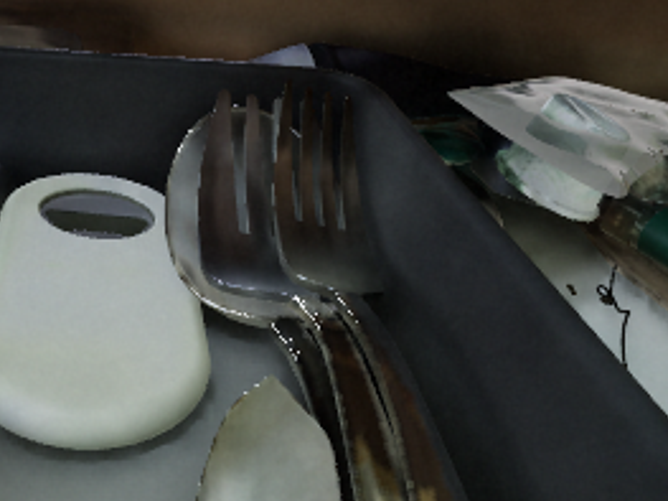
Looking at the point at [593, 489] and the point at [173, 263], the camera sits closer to the point at [593, 489].
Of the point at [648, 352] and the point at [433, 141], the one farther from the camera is the point at [433, 141].
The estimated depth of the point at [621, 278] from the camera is 0.255 m.
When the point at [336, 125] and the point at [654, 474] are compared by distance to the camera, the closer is the point at [654, 474].
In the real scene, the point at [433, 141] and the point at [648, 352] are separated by 0.094 m, point to point.
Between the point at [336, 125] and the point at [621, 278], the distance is 0.107 m.
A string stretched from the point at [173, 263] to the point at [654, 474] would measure 0.114 m.
